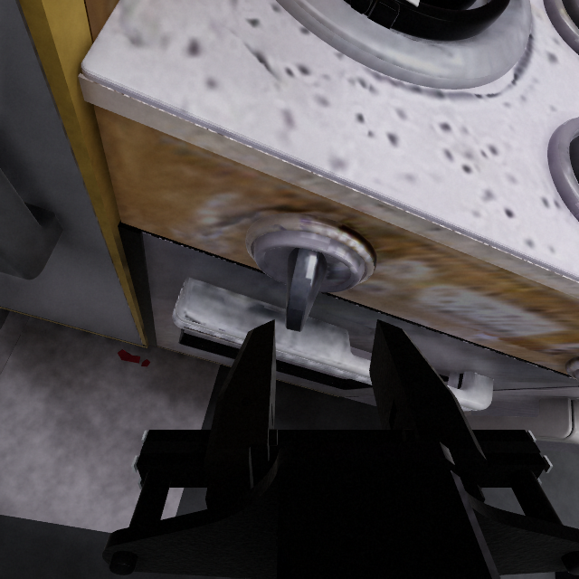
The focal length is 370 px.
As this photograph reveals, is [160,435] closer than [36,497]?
Yes

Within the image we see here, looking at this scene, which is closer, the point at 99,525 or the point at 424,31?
the point at 424,31

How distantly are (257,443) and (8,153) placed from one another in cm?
12.5

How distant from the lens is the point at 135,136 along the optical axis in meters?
0.114

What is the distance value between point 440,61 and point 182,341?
407 mm

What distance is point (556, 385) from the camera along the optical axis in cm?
26.0

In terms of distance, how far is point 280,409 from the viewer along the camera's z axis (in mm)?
585

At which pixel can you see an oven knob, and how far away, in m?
(325,260), 0.144 m

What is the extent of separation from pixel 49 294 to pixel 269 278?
0.235m

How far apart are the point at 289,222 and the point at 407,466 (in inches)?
3.60

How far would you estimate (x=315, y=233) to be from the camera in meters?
0.134

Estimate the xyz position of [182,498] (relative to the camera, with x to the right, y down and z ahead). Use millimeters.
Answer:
(-147, 285, 510)

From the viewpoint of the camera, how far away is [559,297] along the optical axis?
0.147 meters

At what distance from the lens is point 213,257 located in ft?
0.615

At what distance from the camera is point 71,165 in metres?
0.123

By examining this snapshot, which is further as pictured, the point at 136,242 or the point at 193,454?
the point at 136,242

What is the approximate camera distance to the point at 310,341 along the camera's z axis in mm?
236

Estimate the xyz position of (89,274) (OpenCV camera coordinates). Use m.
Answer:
(-0.128, -0.010, 0.238)
